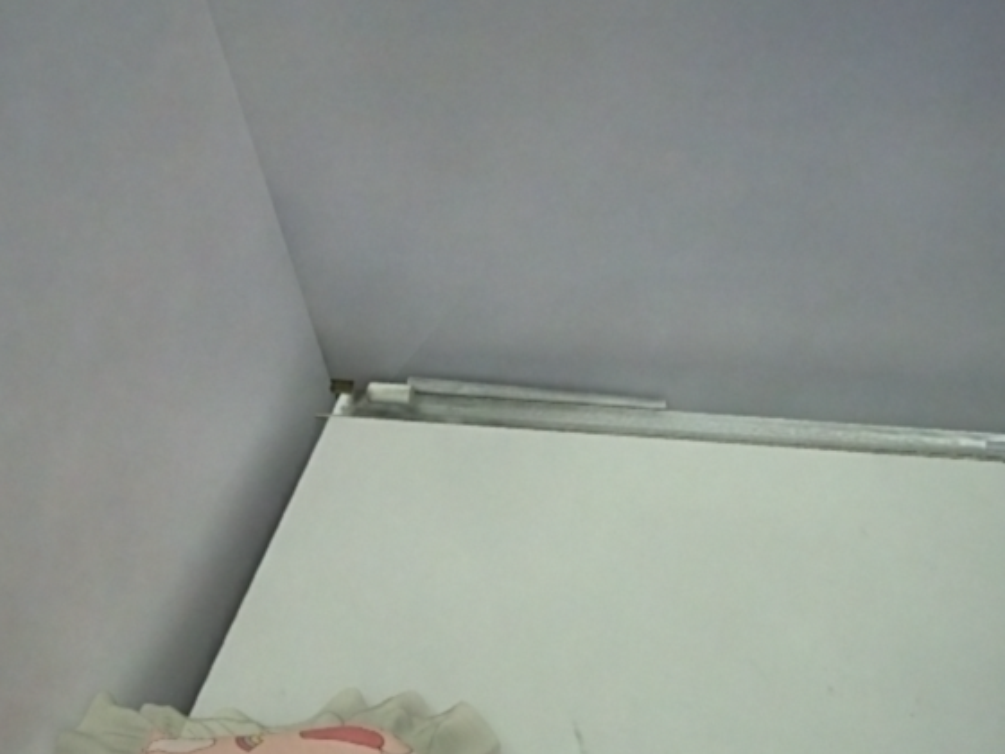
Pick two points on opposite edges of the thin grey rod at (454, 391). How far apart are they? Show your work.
Real size ≈ 15.3 cm
Opposite edges: (367, 390), (617, 395)
Size in pixels = √((617 − 367)² + (395 − 390)²) = 250 px
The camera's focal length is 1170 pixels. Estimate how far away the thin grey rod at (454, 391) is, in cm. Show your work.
Distance = focal length × real size ÷ size in pixels = 1170 × 15.3 ÷ 250 = 71.6 cm
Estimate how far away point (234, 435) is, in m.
0.640
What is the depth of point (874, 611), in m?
0.549
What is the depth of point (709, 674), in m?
0.541
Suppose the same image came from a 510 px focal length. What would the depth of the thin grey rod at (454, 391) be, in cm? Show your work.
Distance = focal length × real size ÷ size in pixels = 510 × 15.3 ÷ 250 = 31.2 cm
